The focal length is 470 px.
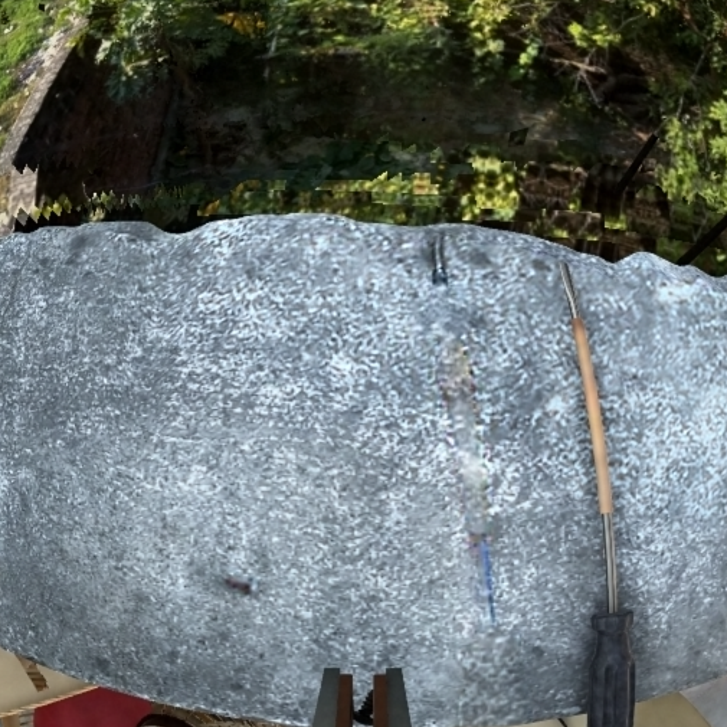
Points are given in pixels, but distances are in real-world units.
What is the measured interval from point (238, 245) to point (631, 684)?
281 mm

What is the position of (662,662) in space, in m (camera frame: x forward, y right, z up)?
(0.160, 0.145, -0.145)

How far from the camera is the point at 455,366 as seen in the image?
0.673 feet

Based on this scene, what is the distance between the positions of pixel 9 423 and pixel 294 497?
164mm

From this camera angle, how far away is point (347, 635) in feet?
0.561

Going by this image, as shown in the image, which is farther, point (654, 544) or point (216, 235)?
point (216, 235)

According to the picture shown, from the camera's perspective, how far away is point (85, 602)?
0.564 feet

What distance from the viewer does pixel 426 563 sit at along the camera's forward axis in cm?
18.0

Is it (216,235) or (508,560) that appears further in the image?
(216,235)

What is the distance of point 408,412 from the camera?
201mm

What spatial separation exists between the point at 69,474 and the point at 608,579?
253mm

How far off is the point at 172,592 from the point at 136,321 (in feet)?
0.432

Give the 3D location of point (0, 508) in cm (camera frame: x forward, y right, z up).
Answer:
(18.4, -19.1, -7.6)

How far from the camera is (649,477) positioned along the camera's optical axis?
0.189m

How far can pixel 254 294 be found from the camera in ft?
0.721

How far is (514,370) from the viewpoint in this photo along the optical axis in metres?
0.206
